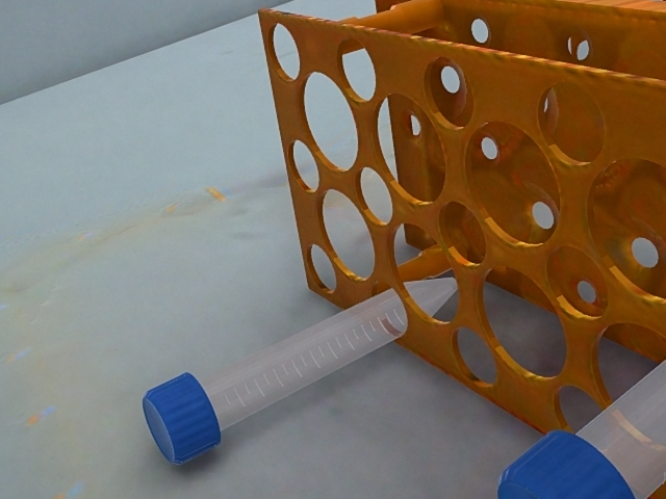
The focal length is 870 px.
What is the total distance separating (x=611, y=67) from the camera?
21.7 centimetres

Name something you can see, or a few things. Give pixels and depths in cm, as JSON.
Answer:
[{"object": "blue capped test tube", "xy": [278, 368], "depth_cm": 24.4}]

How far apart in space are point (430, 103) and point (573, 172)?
1.86 inches

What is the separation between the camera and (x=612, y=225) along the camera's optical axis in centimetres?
23.9

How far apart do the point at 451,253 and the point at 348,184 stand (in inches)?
1.83

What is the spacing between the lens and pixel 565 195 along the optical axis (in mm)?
185

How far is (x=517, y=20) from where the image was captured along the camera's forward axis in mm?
239

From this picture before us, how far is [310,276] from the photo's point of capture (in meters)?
0.308

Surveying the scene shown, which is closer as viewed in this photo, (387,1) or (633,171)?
(633,171)

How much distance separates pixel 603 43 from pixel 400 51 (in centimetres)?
5.2

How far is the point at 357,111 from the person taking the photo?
9.53 inches

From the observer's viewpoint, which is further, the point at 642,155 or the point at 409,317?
the point at 409,317

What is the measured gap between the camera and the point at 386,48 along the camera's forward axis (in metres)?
0.219

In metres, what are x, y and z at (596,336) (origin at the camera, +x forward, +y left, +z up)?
(0.193, -0.059, -0.019)

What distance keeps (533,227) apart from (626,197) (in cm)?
4.5

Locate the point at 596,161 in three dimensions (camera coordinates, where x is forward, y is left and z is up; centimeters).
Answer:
(17.3, -5.4, 1.8)

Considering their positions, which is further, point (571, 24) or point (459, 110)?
point (459, 110)

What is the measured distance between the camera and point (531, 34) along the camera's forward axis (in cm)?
23.7
